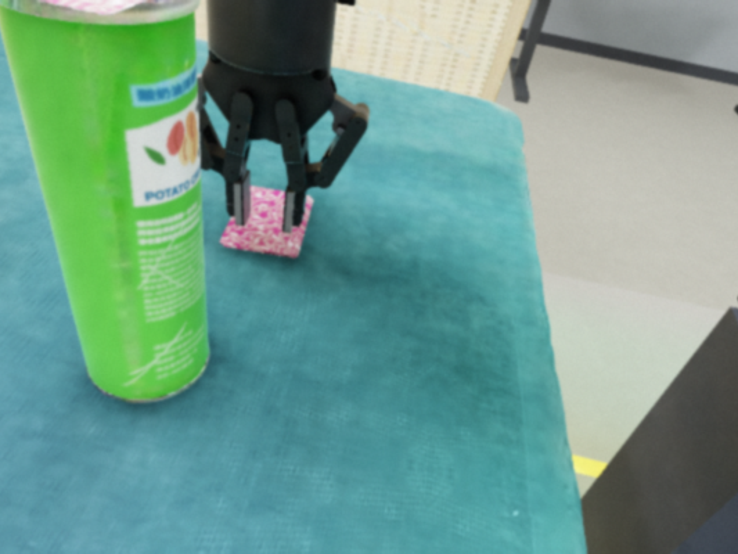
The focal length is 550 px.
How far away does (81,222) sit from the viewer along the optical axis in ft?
0.750

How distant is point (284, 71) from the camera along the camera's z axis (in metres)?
0.314

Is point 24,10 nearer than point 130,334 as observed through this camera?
Yes

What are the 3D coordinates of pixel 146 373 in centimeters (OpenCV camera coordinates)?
(-11.7, 5.0, 29.0)

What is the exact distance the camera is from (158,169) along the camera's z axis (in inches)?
8.76

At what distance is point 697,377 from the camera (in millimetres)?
485

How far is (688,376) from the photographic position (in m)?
0.499

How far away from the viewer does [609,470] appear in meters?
0.607

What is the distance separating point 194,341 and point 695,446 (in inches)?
16.29

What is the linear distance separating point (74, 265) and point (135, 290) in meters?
0.028

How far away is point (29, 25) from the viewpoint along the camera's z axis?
180 mm

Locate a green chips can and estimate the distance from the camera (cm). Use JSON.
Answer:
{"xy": [93, 184], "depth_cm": 21.7}

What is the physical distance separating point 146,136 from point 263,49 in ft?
0.396

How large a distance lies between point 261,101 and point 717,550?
485mm

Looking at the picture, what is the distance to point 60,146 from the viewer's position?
8.16 inches

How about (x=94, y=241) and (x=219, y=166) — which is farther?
(x=219, y=166)

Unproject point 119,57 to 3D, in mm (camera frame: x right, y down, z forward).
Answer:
(-85, -75, 189)
